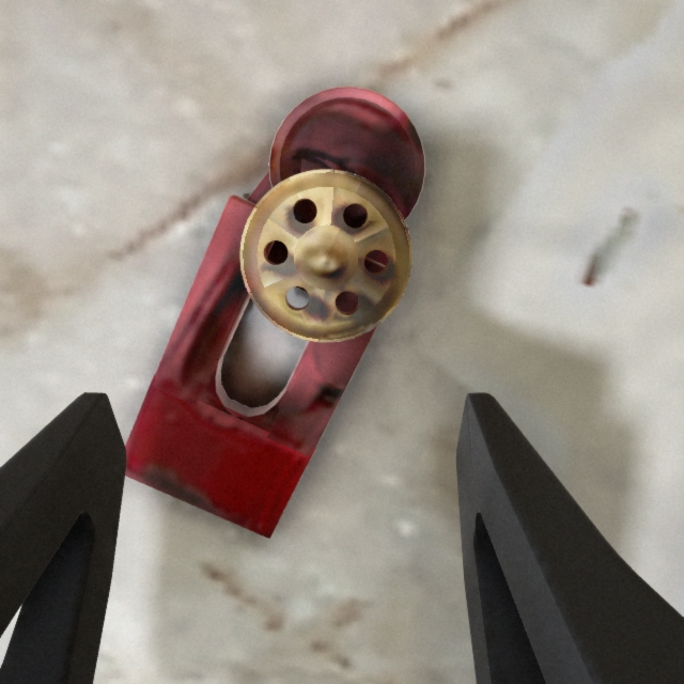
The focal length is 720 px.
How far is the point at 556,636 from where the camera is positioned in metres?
0.058

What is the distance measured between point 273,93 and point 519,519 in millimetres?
109

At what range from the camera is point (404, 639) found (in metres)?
0.166

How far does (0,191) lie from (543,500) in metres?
0.129

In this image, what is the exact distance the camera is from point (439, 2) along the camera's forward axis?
14.4 cm

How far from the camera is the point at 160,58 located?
145mm

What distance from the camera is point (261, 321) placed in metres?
0.154

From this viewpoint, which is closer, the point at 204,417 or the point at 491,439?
the point at 491,439

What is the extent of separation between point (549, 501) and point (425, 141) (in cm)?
9.7

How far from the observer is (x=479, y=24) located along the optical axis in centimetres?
14.5

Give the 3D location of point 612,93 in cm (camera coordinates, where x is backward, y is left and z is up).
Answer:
(-14.8, -5.6, 5.1)

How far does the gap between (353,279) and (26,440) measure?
0.085m

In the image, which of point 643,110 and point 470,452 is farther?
point 643,110

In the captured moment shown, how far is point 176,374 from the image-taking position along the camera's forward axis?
0.146 meters

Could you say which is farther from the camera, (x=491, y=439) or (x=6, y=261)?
(x=6, y=261)

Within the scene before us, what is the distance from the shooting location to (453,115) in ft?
0.485

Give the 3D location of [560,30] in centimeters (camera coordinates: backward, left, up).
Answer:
(-14.6, -4.4, 6.3)

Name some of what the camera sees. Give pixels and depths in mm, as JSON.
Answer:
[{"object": "red lever cap", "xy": [307, 228], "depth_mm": 121}]
